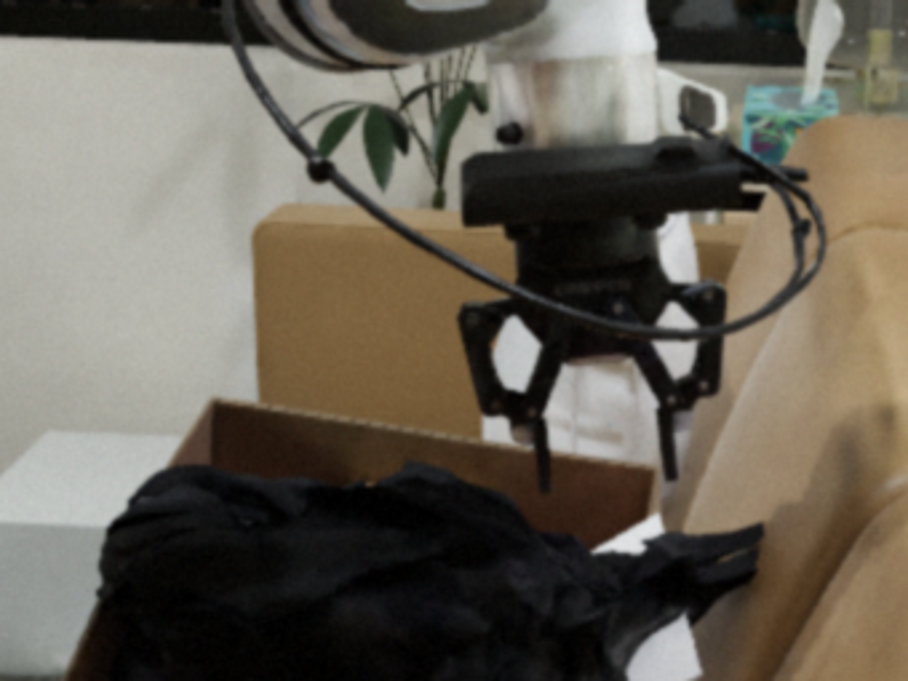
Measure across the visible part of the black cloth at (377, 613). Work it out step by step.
True size ≈ 30.4 cm
Opposite edges: (99, 571), (635, 653)
Apparent size = √((635 - 99)² + (653 - 571)²) = 542 px
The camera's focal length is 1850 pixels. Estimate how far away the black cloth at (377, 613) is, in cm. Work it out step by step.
Depth = focal length × true size / apparent size = 1850 × 30.4 / 542 = 103.8 cm
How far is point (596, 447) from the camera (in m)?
1.593
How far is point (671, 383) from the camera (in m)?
0.972
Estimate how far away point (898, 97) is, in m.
2.704
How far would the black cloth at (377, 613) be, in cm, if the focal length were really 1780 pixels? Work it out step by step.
Depth = focal length × true size / apparent size = 1780 × 30.4 / 542 = 99.8 cm
